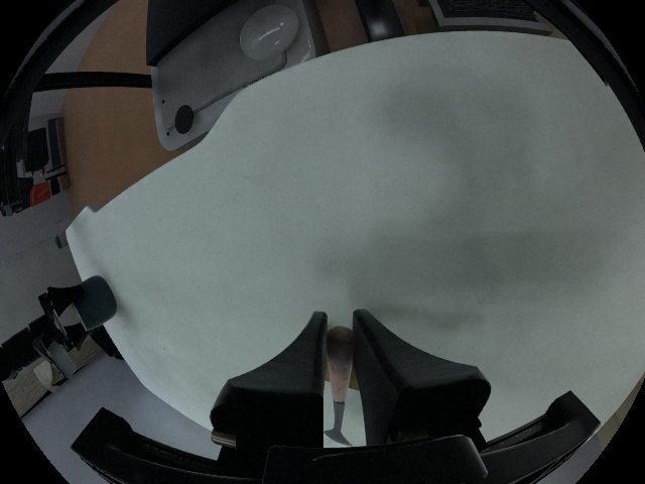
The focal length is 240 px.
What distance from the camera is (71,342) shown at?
0.797 ft

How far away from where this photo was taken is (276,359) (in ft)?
0.198

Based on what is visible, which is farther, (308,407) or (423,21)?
(423,21)

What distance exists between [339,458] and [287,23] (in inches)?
18.36

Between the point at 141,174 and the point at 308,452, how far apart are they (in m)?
1.848

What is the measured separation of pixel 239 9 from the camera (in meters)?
0.298

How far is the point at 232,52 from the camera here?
1.116 ft

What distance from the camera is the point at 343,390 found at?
109mm

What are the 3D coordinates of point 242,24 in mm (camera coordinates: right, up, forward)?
(-154, 417, 311)

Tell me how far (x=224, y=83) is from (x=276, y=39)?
0.138 metres

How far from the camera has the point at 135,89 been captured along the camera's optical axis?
3.529ft

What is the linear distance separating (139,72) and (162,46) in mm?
1301

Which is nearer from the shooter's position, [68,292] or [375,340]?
[375,340]

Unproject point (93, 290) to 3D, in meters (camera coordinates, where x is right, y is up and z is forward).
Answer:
(-0.404, -0.086, 0.282)

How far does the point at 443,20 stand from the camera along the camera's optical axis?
350mm

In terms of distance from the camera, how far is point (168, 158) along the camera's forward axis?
114.8 centimetres

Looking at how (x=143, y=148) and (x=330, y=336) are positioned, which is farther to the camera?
(x=143, y=148)
